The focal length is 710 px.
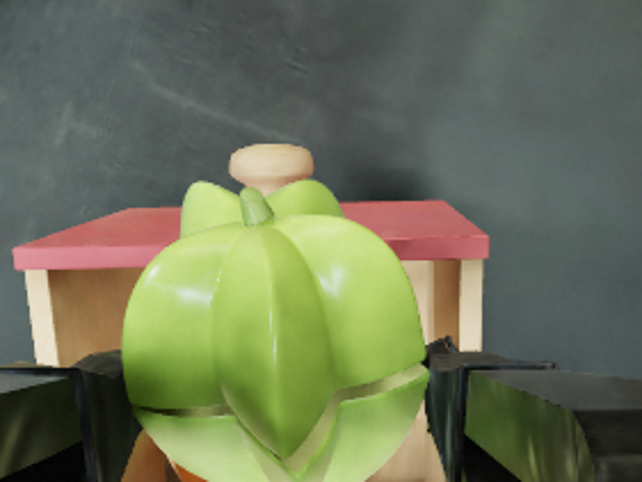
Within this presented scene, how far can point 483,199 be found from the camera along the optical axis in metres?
0.26

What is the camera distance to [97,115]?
0.874 ft

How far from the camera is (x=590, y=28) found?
25.3 cm

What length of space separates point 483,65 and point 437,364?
0.563 ft

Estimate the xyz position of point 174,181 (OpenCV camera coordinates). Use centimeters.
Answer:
(-5.4, -2.1, 26.9)

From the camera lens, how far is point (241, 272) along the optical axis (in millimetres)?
101

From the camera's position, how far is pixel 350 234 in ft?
0.35

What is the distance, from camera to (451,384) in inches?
4.03

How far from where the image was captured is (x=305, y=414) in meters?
0.10

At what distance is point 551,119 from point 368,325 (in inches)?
6.98

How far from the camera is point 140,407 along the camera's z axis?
119 millimetres

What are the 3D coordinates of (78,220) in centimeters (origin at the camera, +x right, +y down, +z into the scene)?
(-9.1, -0.7, 27.3)
